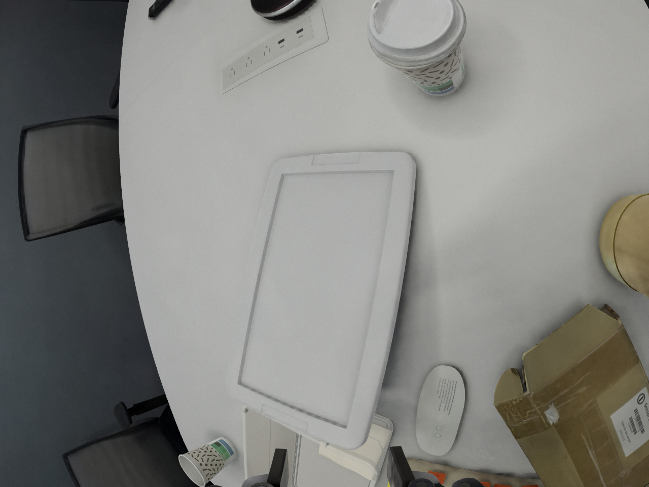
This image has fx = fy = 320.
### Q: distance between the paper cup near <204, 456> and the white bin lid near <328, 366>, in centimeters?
45.5 cm

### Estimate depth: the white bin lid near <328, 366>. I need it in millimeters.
328 mm

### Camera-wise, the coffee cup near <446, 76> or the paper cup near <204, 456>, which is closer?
the coffee cup

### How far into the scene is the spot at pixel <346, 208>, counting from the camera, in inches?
14.4 in

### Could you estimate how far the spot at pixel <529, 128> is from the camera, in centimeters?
27.6 cm

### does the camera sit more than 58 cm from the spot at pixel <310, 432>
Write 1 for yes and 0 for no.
0

